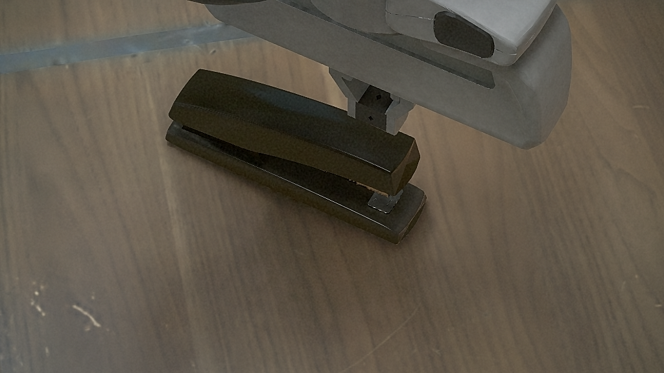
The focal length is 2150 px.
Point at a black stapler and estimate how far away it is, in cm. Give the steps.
Pixel: (334, 168)
Edge pixels: (180, 90), (425, 200)
Size in pixels = √((425 − 180)² + (200 − 90)²) = 269 px
Real size ≈ 15.5 cm
Distance from the camera = focal length × real size ÷ size in pixels = 2150 × 15.5 ÷ 269 = 123.9 cm
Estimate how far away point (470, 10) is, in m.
1.02
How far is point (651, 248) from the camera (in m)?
1.23
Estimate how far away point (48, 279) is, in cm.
121.6
